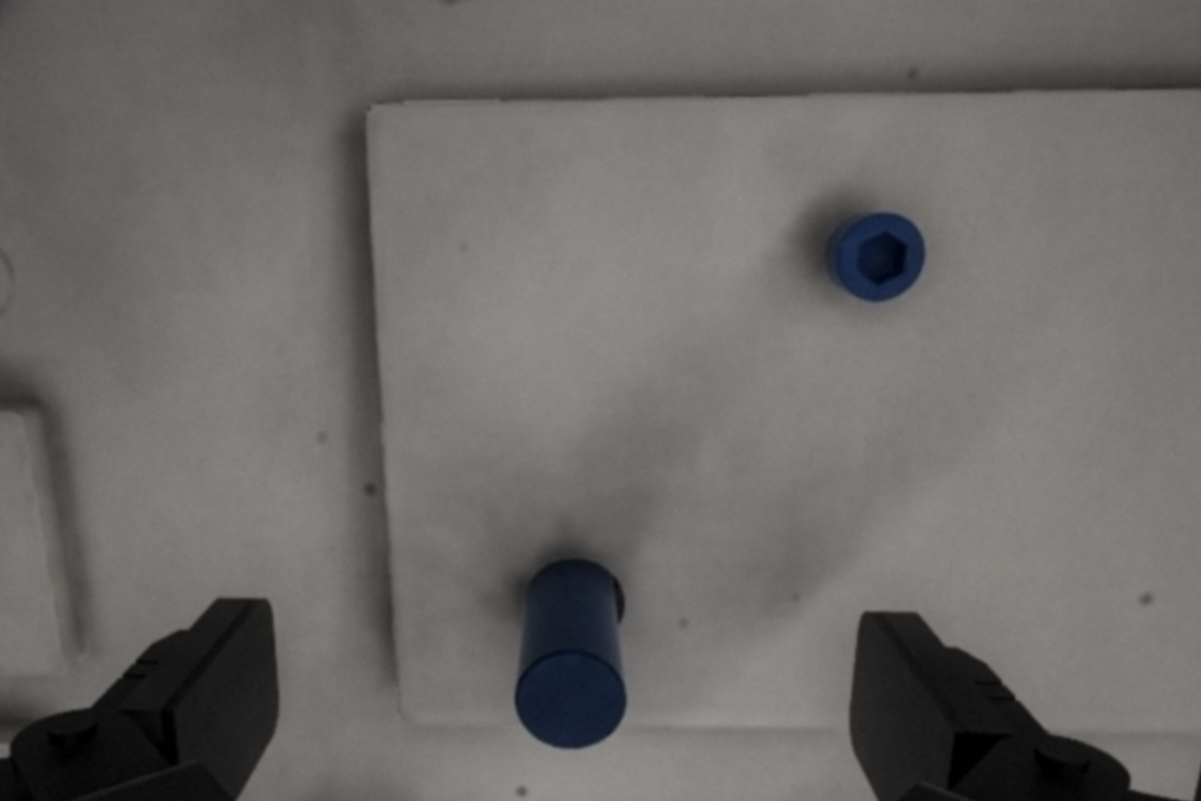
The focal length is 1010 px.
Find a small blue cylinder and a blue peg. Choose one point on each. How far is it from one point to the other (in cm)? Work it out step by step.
Small blue cylinder: pixel (856, 261), depth ~ 14.3 cm
Blue peg: pixel (577, 679), depth ~ 14.1 cm
Difference in the image plane ~ 7.1 cm
Depth difference = 14.3 - 14.1 = 0.2 cm
Straight-line distance = sqrt(difference in the image plane**2 + depth difference**2) = sqrt(7.1**2 + 0.2**2) = 7.1 cm
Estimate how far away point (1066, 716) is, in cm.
17.8
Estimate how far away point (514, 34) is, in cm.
16.2
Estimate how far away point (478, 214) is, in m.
0.157
